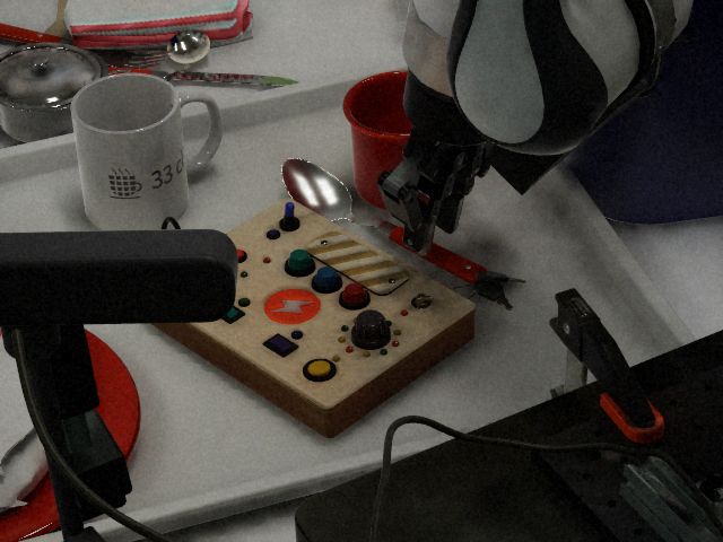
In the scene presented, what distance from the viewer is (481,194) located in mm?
1672

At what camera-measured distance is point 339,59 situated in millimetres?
1841

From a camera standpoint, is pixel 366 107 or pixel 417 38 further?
pixel 366 107

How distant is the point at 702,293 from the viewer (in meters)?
1.577

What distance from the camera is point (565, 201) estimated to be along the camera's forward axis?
1.638 m

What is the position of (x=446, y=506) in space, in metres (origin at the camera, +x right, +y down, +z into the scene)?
(0.047, 0.131, 1.210)

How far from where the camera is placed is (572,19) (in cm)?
127.0

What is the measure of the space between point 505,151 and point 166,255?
1.826 ft

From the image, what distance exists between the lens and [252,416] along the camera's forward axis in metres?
1.481

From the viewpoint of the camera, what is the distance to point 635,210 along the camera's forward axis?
5.351 feet

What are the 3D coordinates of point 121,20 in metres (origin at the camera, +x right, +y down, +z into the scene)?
(-0.205, -0.213, 1.851)

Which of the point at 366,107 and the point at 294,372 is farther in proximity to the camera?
the point at 366,107

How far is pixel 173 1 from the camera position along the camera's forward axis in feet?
6.122

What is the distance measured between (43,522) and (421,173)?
14.21 inches

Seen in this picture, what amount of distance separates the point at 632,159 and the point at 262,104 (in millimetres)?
321

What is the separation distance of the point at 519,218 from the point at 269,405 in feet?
0.903

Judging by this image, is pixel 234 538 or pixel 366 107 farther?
pixel 366 107
